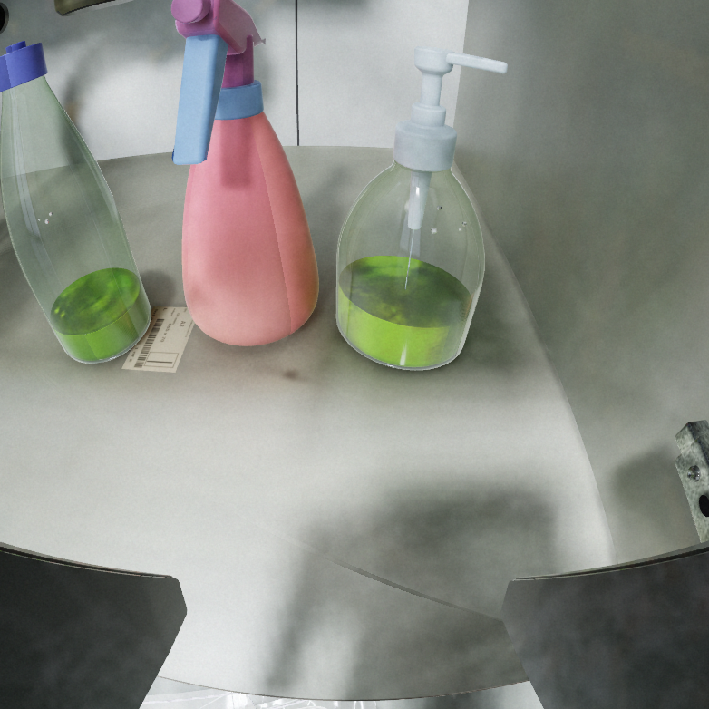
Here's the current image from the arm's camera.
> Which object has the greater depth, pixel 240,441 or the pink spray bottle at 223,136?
pixel 240,441
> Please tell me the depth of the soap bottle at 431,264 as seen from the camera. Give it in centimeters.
18.7cm
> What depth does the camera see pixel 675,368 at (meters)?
0.138m
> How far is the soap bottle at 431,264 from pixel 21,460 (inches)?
10.1in
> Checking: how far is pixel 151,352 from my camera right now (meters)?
0.245m
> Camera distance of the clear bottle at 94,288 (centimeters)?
19.7cm
